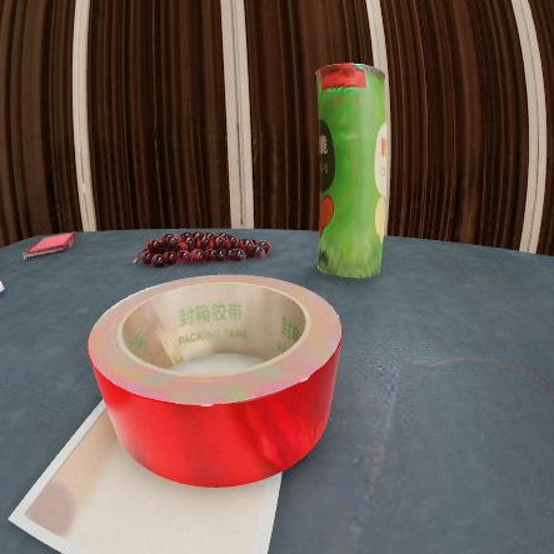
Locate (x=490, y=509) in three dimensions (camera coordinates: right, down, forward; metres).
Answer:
(0.088, 0.086, 0.079)

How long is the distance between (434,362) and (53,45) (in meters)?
1.170

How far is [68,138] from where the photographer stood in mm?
739

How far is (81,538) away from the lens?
0.210 ft

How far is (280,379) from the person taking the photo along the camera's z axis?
0.299 feet

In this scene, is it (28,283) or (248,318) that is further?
(28,283)

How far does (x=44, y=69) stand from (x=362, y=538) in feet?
3.821

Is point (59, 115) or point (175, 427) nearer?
point (175, 427)

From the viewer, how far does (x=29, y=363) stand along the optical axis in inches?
6.14

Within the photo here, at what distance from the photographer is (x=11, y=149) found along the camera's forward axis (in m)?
0.657

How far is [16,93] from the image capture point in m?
0.603

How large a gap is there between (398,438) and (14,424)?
0.188 metres

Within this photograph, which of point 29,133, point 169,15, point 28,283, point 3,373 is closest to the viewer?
point 3,373

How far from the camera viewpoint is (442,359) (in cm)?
17.8

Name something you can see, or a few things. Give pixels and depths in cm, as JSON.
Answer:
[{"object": "red tape roll", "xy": [266, 428], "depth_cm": 8.9}, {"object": "red flat case", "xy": [49, 244], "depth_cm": 44.0}, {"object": "white picture card", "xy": [101, 477], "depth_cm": 9.1}]

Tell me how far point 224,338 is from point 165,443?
9.2cm

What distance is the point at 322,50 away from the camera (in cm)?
74.2

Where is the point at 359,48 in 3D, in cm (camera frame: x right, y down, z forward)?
(28.9, -72.5, 80.4)
